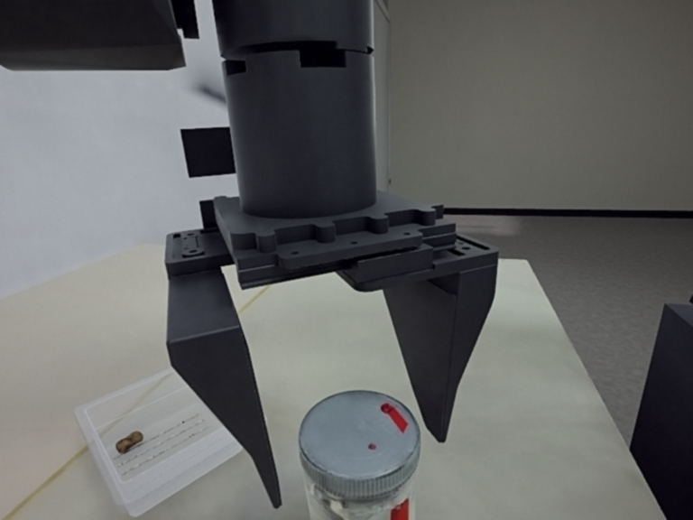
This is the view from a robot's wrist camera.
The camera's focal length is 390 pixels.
Give the range difference of the spot at column 549, row 505 relative to the spot at column 352, row 273.
Roughly 119 mm.
Give the range difference of the spot at column 86, row 71 relative to the spot at column 320, row 250.
Roughly 650 mm.
Give the range difference of the spot at column 486, row 510 relative to the spot at column 394, row 220.
Roughly 107 mm.
If I'm looking through this camera, how far away is the spot at column 133, row 78?
Roughly 888 mm.
The spot at column 549, row 505 and the spot at column 320, row 250: distance?
Roughly 250 mm.
Any idea how far the spot at column 86, row 71 is from the spot at column 486, row 510?
Roughly 959 mm.
